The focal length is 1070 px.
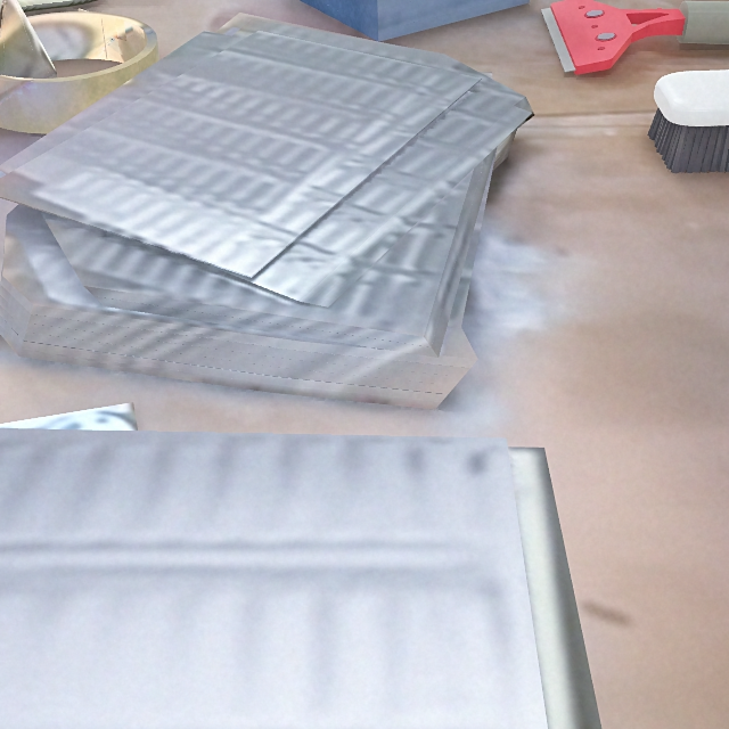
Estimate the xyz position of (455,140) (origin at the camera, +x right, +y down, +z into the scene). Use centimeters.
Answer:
(3.7, -9.2, 44.4)

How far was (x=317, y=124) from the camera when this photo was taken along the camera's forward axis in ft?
1.474

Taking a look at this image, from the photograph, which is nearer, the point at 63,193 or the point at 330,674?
the point at 330,674

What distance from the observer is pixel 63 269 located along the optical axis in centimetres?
37.8

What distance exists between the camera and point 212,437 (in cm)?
18.2

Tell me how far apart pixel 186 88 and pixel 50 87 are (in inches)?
2.82

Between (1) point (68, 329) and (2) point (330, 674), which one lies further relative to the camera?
(1) point (68, 329)

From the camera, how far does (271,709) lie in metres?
0.140

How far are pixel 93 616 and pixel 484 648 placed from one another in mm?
55

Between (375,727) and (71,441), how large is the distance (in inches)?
2.93

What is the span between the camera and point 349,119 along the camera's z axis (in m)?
0.454

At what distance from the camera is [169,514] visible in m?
0.168

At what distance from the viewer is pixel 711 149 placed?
0.486m

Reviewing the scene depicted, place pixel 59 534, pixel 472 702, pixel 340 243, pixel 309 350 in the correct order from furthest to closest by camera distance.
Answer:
pixel 340 243, pixel 309 350, pixel 59 534, pixel 472 702

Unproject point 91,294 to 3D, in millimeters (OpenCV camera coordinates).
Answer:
(-93, -24, 365)

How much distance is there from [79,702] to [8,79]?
424 mm

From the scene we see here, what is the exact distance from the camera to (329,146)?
433 millimetres

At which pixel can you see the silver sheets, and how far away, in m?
(255,191), 0.402 m

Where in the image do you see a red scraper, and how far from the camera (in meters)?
(583,50), 0.589 meters
